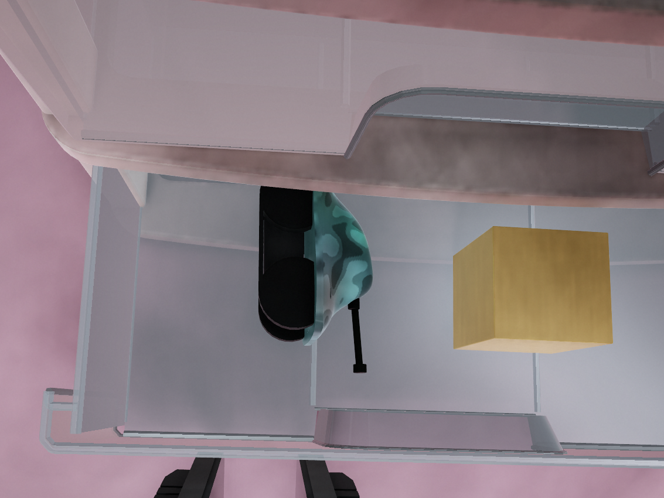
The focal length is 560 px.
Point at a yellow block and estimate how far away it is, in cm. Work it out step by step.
Location: (504, 292)
Endpoints: (453, 290), (610, 290)
Size in the image = 610 - 453 = 157 px
Real size ~ 4.6 cm
Depth = focal length * real size / size in the image = 560 * 4.6 / 157 = 16.4 cm
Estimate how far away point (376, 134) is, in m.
0.132
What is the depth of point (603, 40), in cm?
7.7
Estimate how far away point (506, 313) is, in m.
0.157
